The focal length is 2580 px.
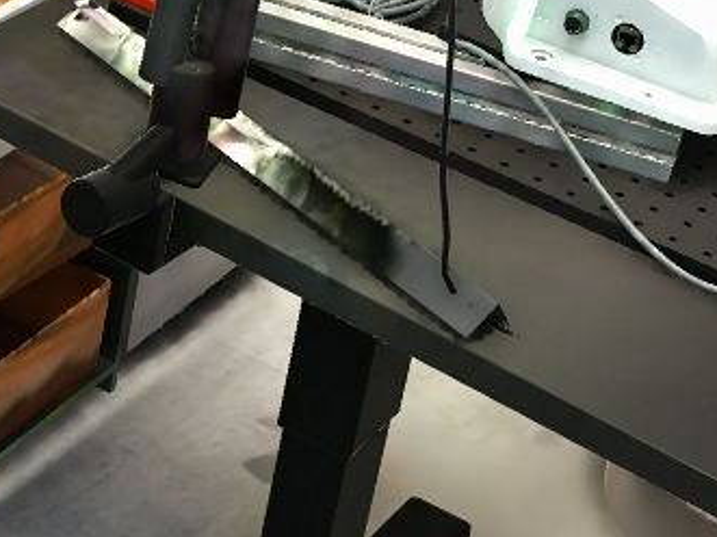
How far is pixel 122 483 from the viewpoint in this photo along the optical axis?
254.7cm

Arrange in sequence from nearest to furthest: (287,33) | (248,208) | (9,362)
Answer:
1. (248,208)
2. (287,33)
3. (9,362)

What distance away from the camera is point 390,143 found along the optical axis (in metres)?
1.76

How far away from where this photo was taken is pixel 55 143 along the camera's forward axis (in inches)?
66.58

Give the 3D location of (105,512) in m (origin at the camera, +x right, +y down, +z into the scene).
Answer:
(-0.245, 0.236, 2.506)

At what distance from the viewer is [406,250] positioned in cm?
161.0

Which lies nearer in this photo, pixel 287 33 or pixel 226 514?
pixel 287 33

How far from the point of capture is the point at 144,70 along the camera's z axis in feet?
5.34

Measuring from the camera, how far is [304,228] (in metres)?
1.65

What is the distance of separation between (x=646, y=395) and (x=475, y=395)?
1.23 metres

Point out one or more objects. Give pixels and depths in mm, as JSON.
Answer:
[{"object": "metal strip", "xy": [315, 187], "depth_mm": 1657}]

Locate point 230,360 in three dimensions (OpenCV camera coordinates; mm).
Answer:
(-136, 98, 2754)

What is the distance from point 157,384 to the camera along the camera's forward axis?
106.06 inches

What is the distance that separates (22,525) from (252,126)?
876mm

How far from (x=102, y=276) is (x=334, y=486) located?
0.60 m

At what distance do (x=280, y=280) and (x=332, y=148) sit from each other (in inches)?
5.71

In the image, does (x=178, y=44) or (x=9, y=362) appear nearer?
(x=178, y=44)

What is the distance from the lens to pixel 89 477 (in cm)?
254.6
